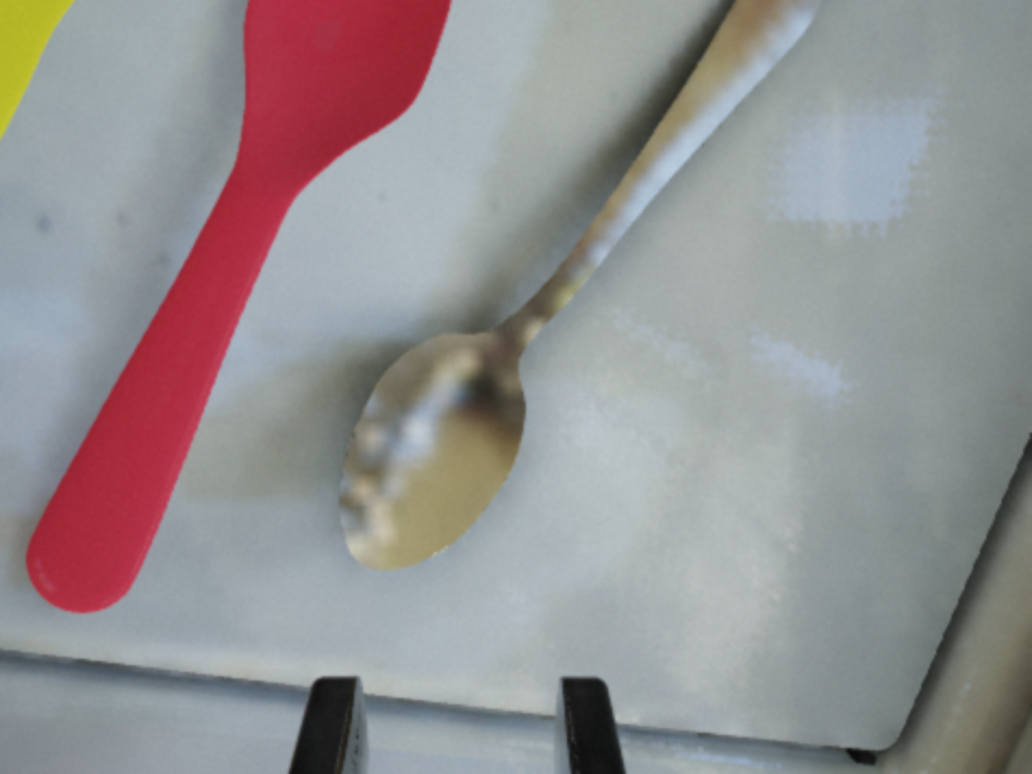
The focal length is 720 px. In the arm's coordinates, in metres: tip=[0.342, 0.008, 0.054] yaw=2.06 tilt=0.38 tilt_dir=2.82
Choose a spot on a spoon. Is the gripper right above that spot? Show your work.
Spoon: at (424, 431)
Where the gripper would land: (394, 554)
Error right in the image ~ 0.006 m
Error up in the image ~ 0.032 m
Image right, in the arm's axes = (cos(yaw), sin(yaw)) = (cos(2.06), sin(2.06)) = (-0.470, 0.883)
Image up, in the arm's axes = (-sin(yaw), cos(yaw)) = (-0.883, -0.470)
Move = error right * image right + error up * image up = 0.006 * (-0.470, 0.883) + 0.032 * (-0.883, -0.470) = (-0.031, -0.010) m
Target = tip + move = (0.342, 0.008) + (-0.031, -0.010) = (0.311, -0.002) m
Distance to move = sqrt((-0.031)**2 + (-0.010)**2) = 0.033 m
Lined up (within 0.02 m)? 0.033 >= 0.02, so no
